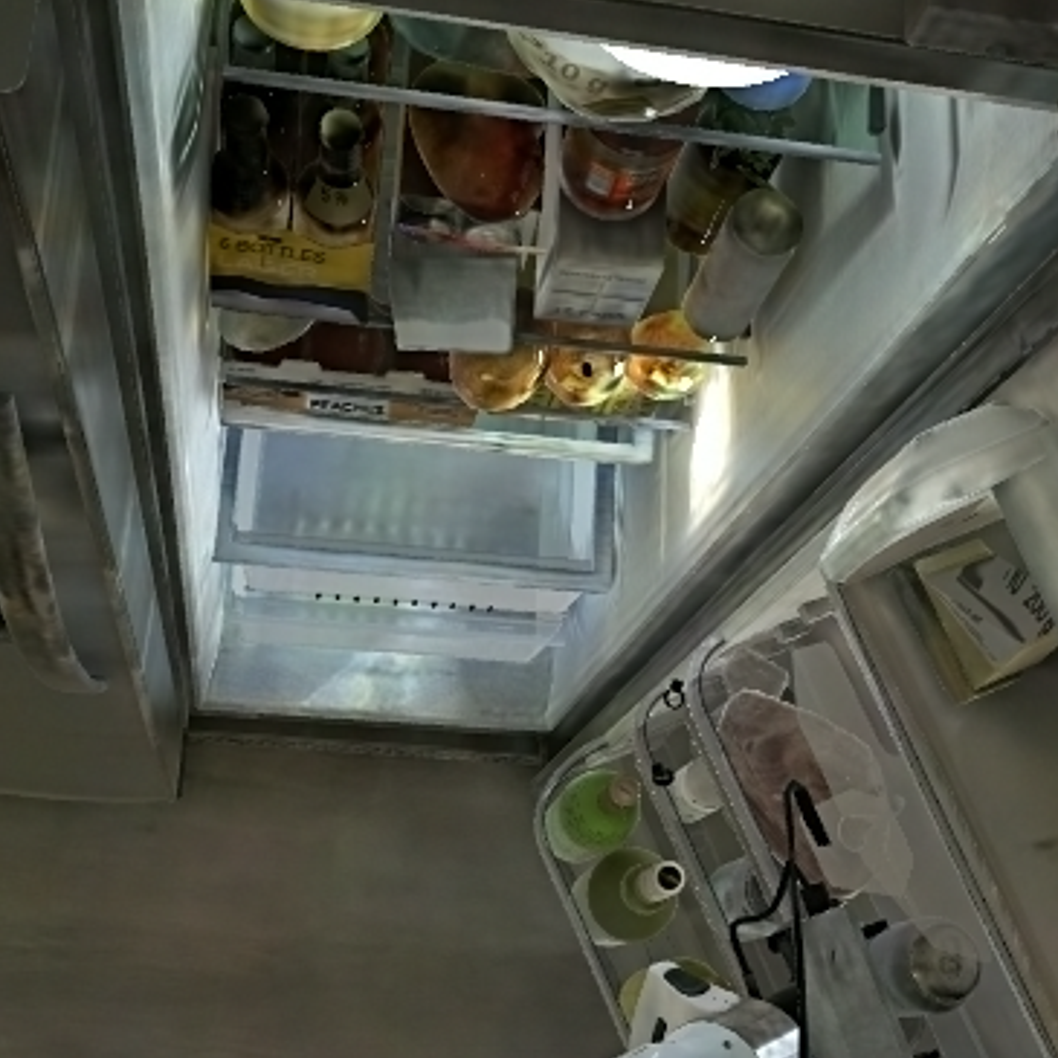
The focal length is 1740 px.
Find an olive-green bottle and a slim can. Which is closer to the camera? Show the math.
Olive-green bottle: pixel (627, 894), depth: about 153.2 cm
Slim can: pixel (705, 305), depth: about 134.4 cm
Comparison: 134.4 < 153.2
Closer to the camera: slim can
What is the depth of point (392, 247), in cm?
135.5
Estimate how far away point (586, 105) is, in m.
1.01
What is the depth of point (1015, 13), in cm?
75.1
